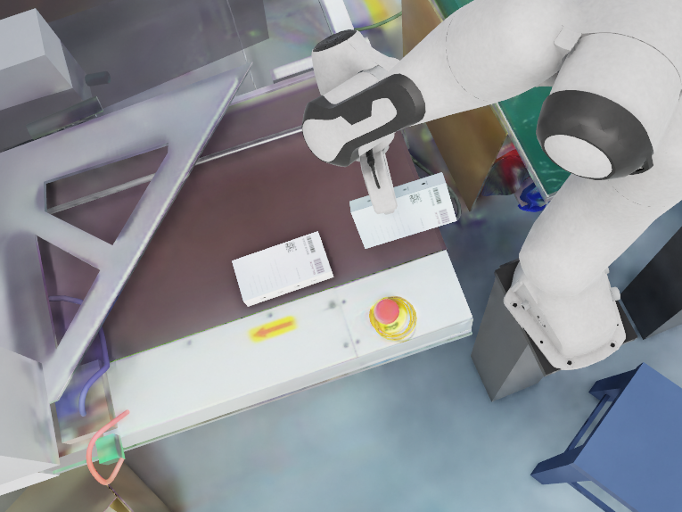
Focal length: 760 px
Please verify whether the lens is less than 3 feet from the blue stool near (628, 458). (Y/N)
N
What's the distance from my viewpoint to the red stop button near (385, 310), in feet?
Close to 4.2 feet.
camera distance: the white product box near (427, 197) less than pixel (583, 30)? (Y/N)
N
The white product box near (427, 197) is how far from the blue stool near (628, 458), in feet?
Approximately 2.6 feet.
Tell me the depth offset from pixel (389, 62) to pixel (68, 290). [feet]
About 1.2 feet further away.
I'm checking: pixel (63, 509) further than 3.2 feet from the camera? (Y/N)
Y
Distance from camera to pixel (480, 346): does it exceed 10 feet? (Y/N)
N
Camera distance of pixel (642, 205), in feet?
Pixel (642, 205) sits about 2.7 feet away.
